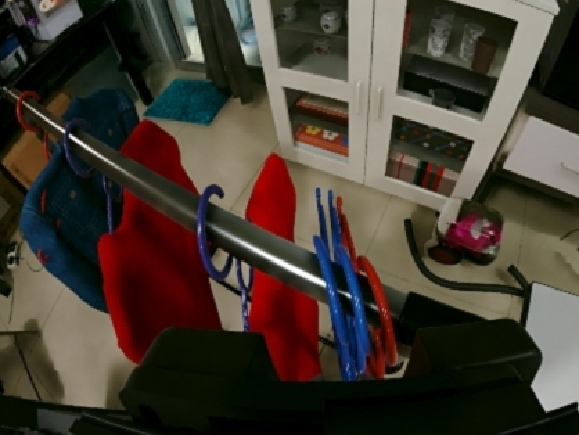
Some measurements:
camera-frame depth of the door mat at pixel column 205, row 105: 68.7 inches
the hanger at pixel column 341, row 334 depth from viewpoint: 6.1 inches
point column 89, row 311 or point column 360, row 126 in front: Point column 360, row 126
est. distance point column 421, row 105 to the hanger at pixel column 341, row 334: 33.7 inches
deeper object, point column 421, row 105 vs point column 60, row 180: Point column 421, row 105
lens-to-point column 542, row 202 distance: 45.0 inches
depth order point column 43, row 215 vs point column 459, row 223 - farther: Point column 459, row 223
